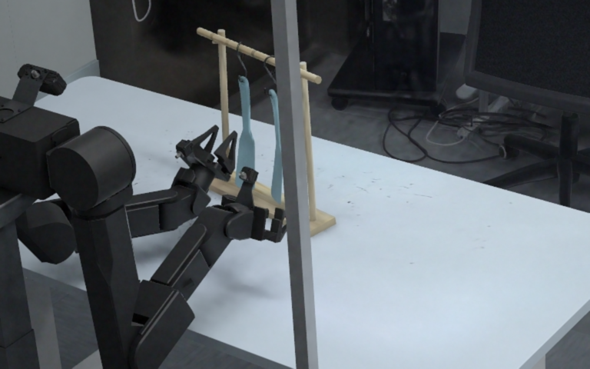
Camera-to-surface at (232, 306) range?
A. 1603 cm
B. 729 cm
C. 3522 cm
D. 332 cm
D
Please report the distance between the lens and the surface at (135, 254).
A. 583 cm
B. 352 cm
B
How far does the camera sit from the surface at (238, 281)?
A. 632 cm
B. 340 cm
B
